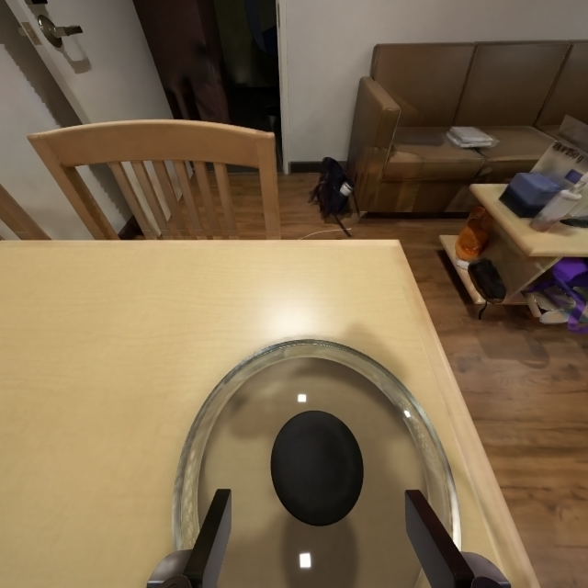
Input: If you stretched a string from the surface at (330,513) straight to the surface at (220,518), how long would it be? Report lengths in cm. Return JSON.
Output: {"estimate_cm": 5.9}
Input: If you stretched a string from the surface at (108,443) straight to the surface at (48,293), how long would it be? Report lengths in cm. Return JSON.
Output: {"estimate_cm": 25.0}
Input: If you stretched a string from the surface at (529,577) straight to the surface at (514,313), how long would it be? Report lengths in cm. Return JSON.
Output: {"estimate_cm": 142.5}
Input: Checking: how far is the surface at (48,293) from my camera right now? Report lengths in cm. Return JSON.
Output: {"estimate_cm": 32.3}
Input: Depth reading at the surface at (514,375)? Report lengths in cm. Return JSON.
Output: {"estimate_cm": 99.7}
Input: Out of the surface at (330,513) and the surface at (529,577), which is closer in? Return JSON.
Output: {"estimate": "surface at (330,513)"}
Input: Pick the nearer of the surface at (514,313) and the surface at (108,443). Return JSON.
Output: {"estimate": "surface at (108,443)"}
Input: At what distance from the camera does the surface at (220,518) appear? Report lengths in cm. Return JSON.
Output: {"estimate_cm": 9.8}
